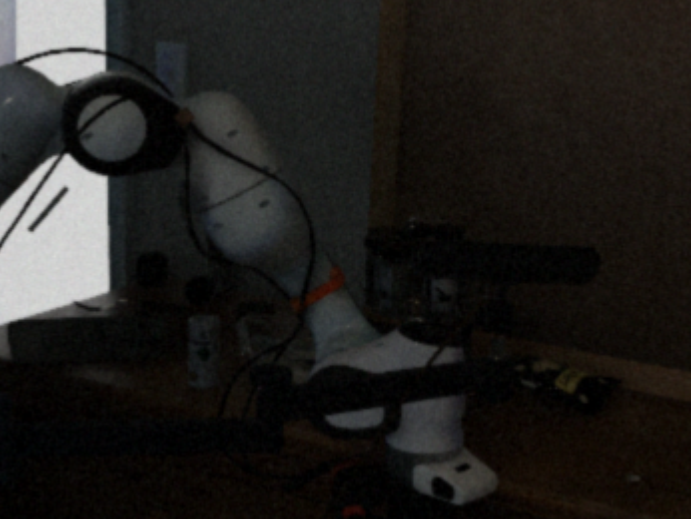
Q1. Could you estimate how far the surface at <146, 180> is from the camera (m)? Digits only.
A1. 2.82

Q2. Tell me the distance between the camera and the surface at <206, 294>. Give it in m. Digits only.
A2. 2.63

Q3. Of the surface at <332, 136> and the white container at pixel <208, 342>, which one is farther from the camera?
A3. surface at <332, 136>

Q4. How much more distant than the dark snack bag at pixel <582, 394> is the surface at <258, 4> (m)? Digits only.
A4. 0.45

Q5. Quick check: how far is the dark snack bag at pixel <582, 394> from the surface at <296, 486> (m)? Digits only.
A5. 0.44

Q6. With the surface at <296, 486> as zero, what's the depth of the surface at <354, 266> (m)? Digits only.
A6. 0.68

